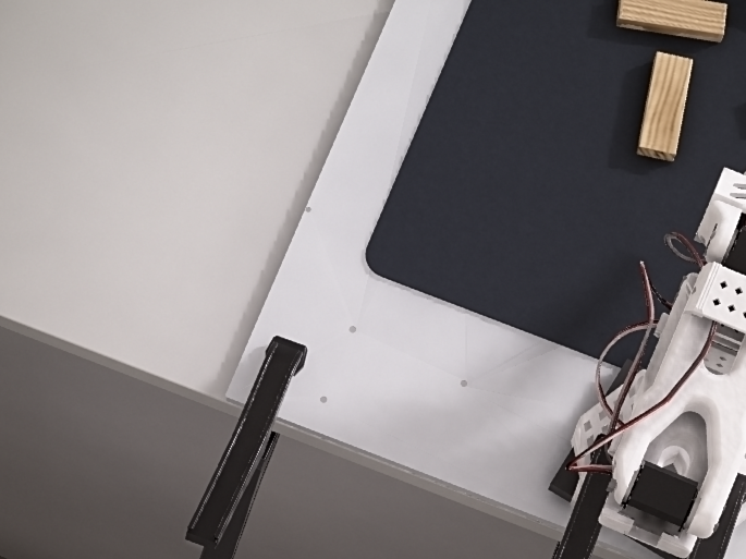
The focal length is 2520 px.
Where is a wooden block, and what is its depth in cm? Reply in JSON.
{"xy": [656, 112], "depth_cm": 149.0}
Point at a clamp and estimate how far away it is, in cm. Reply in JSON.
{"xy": [224, 521], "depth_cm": 135.0}
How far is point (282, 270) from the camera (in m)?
1.45
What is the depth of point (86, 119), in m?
1.48
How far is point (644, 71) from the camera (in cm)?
151.1
